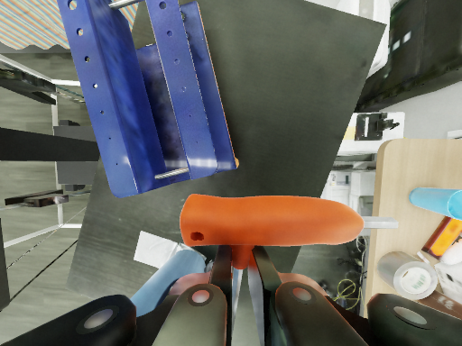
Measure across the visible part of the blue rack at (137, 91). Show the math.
Physical size: about 12.2 cm
Edges: (84, 100), (212, 67)
Apparent size = sqrt((212 - 84)^2 + (100 - 67)^2) = 132 px
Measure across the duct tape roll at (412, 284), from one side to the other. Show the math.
Physical size: about 11.4 cm
Edges: (397, 292), (416, 257)
Apparent size = sqrt((416 - 397)^2 + (292 - 257)^2) = 40 px
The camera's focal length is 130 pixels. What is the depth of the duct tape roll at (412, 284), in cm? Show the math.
Depth = focal length * physical size / apparent size = 130 * 11.4 / 40 = 37.0 cm
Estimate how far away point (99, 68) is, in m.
0.107
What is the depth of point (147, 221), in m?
0.199
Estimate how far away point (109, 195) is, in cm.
19.9
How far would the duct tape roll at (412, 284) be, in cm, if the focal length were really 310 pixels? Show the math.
Depth = focal length * physical size / apparent size = 310 * 11.4 / 40 = 88.3 cm
